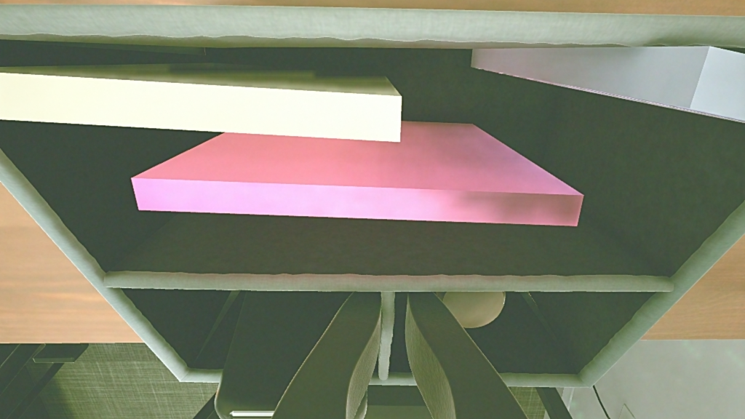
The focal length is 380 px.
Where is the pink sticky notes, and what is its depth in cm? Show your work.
Pixel: (499, 177)
Endpoints: (164, 161), (552, 175)
Span in pixels = √((552 − 164)² + (175 − 161)²) = 388 px
Physical span ≈ 10.7 cm
Distance from the camera = focal length × physical span / span in pixels = 380 × 10.7 / 388 = 10.5 cm
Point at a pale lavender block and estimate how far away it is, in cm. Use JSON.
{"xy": [653, 76], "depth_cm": 6.0}
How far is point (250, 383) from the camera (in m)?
0.144
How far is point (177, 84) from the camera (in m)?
0.066
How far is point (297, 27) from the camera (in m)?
0.061
